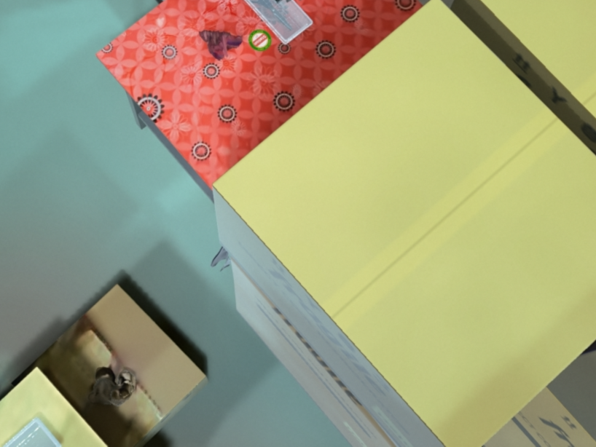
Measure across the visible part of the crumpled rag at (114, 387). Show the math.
Real span ≈ 14.0 cm
Endpoints: (94, 384), (133, 390)
Span in the image = √((133 - 94)² + (390 - 384)²) = 39 px
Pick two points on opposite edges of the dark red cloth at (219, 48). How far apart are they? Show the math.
Real span ≈ 9.1 cm
Endpoints: (219, 60), (221, 32)
Span in the image = √((221 - 219)² + (60 - 32)²) = 28 px
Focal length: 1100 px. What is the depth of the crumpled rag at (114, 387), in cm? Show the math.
Distance = focal length × real span / span in the image = 1100 × 14.0 / 39 = 394.9 cm
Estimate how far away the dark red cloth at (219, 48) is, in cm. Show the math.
Distance = focal length × real span / span in the image = 1100 × 9.1 / 28 = 357.5 cm
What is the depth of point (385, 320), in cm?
206.8
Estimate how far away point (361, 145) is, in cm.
215.5
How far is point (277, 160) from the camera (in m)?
2.151
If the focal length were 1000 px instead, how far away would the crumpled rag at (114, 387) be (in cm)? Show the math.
Distance = focal length × real span / span in the image = 1000 × 14.0 / 39 = 359.0 cm
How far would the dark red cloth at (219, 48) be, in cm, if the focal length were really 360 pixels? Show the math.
Distance = focal length × real span / span in the image = 360 × 9.1 / 28 = 117.0 cm
